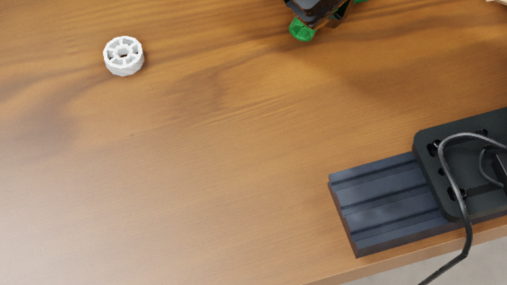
Planning a pinch grasp: is the wheel seen at <116, 45> narrower than the 0.06 m finger gap? (Y/N)
Y.

Need depth of the wheel seen at <116, 45> from the camera. Give it in metres.
0.67 m or so.

